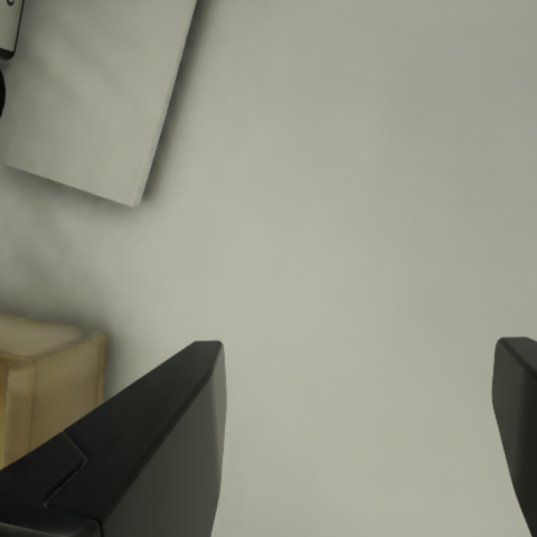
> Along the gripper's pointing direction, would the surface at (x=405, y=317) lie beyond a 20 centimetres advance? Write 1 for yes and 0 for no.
0
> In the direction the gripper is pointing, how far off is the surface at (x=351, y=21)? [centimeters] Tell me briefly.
13.8 centimetres from the fingertips.
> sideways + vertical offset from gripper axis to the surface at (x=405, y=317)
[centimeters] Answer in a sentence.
To line the gripper up with the surface at (x=405, y=317) in its own frame, it should move 2.4 centimetres right and 4.2 centimetres down.
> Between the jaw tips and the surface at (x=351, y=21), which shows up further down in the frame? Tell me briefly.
In the frame, the jaw tips appear further down.
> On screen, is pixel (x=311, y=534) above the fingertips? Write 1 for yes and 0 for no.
0.
